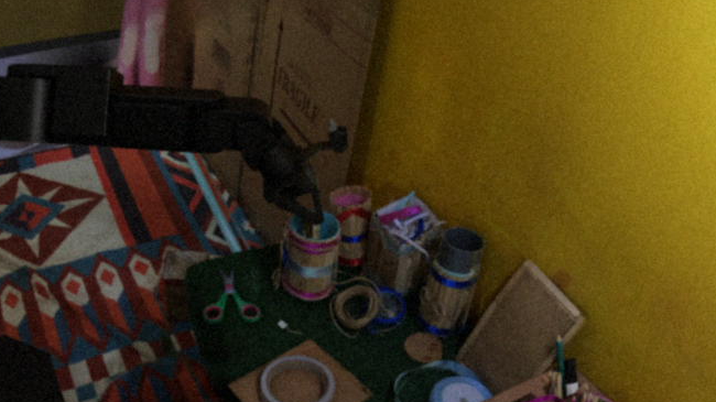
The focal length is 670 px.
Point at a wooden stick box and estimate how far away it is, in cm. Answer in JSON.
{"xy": [416, 261], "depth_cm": 101.6}
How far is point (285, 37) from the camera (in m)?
1.307
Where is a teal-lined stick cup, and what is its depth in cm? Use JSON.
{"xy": [310, 275], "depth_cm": 97.9}
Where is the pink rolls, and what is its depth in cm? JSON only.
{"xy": [149, 2], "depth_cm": 172.9}
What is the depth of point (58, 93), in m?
0.806
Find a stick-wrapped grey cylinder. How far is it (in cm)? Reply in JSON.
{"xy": [464, 265], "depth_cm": 92.7}
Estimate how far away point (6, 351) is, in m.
0.860
